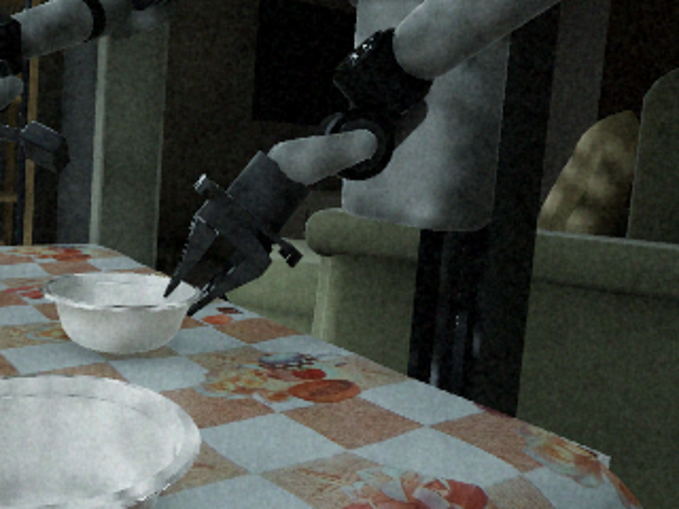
**Question:** How far is it from pixel 624,278 over to the white bowl at 88,297?
**Answer:** approximately 36.3 inches

**Question:** Estimate the distance between the camera and the white bowl at 88,297.
**Answer:** approximately 22.3 inches

**Question:** Please give distance of pixel 228,317 from pixel 111,138.
**Answer:** approximately 73.7 inches

**Question:** Depth check: which is nearer the camera, pixel 111,138 or pixel 376,384?
**Answer:** pixel 376,384

**Question:** Is the distance from the camera to pixel 624,278 smaller than the distance from the camera to pixel 480,418?
**Answer:** no

